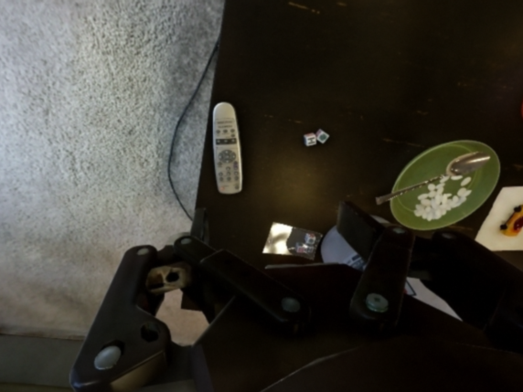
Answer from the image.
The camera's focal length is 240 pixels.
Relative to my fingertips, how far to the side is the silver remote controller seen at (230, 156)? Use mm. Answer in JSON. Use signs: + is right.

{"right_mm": -16}

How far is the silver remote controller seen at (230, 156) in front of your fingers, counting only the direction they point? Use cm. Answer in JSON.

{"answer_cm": 26.5}

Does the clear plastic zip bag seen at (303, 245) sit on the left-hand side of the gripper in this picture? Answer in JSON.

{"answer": false}

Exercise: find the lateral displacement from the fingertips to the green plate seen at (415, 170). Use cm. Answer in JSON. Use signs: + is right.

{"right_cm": 33.0}

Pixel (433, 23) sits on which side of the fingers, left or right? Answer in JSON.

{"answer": "right"}

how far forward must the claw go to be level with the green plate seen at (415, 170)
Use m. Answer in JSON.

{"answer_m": 0.276}

